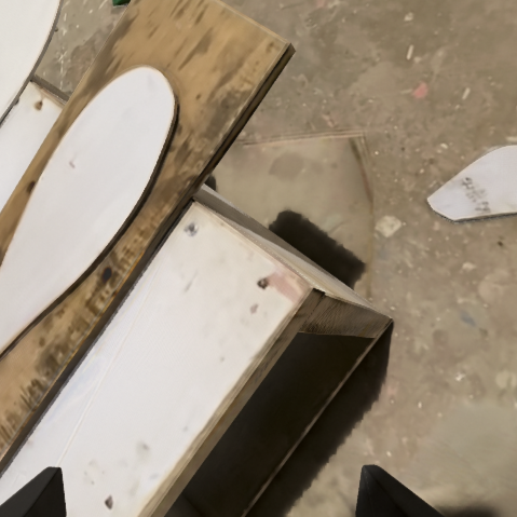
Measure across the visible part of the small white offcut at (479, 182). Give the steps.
Real size ≈ 5.6 cm
Opposite edges: (476, 160), (485, 217)
Apparent size = sqrt((485 - 476)^2 + (217 - 160)^2) = 58 px
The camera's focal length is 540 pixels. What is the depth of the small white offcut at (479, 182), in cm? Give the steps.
Depth = focal length * real size / apparent size = 540 * 5.6 / 58 = 52.1 cm
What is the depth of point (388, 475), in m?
0.10
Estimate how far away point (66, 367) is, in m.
0.30
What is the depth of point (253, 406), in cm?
55.4
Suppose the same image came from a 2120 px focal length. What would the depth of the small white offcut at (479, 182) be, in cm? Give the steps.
Depth = focal length * real size / apparent size = 2120 * 5.6 / 58 = 204.7 cm
